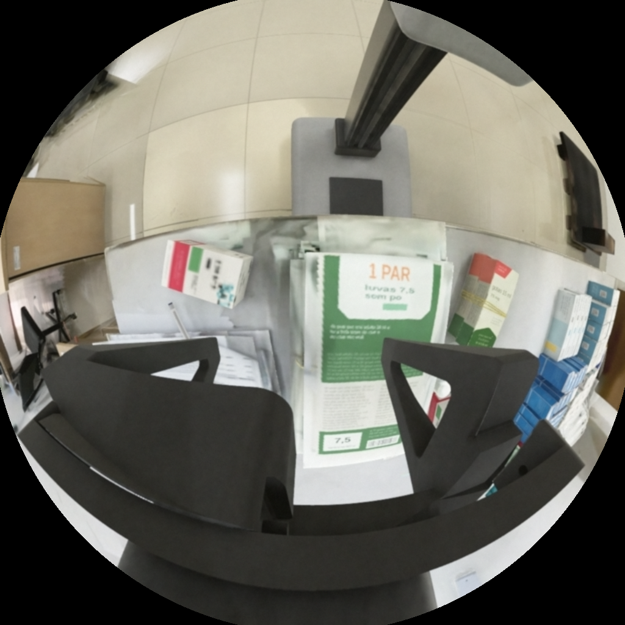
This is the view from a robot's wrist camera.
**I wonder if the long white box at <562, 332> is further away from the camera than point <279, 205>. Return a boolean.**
False

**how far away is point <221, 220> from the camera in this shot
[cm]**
91.6 cm

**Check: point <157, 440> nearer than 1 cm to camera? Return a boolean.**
False

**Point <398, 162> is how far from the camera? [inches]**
26.4 in

